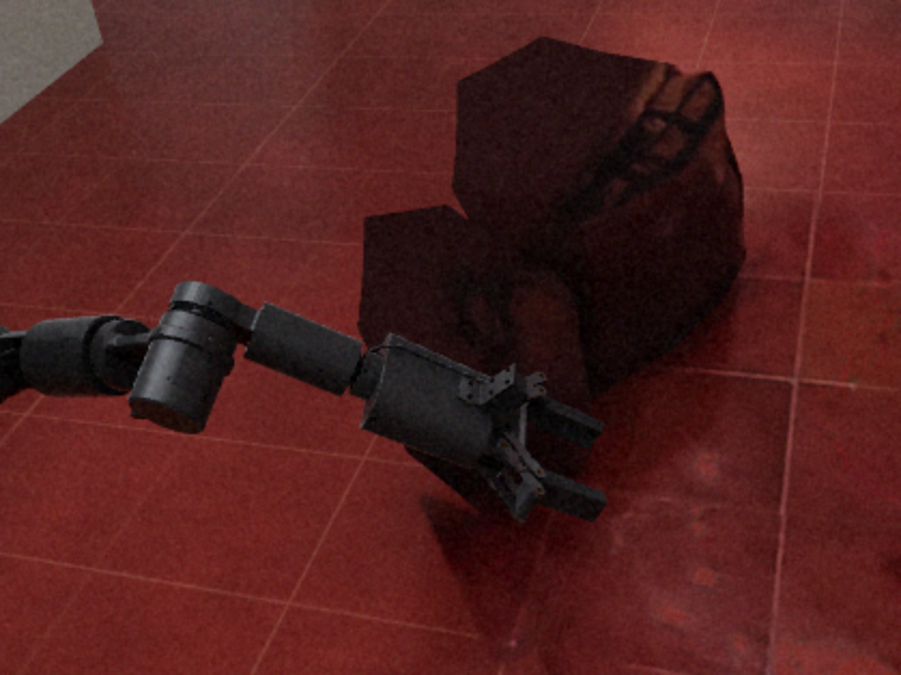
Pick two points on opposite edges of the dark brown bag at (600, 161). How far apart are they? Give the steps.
True size ~ 68.9 cm
Endpoints: (524, 46), (705, 317)
Apparent size = sqrt((705 - 524)**2 + (317 - 46)**2) = 326 px
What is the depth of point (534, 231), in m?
2.135
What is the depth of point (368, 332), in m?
1.868
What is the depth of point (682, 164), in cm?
222.4
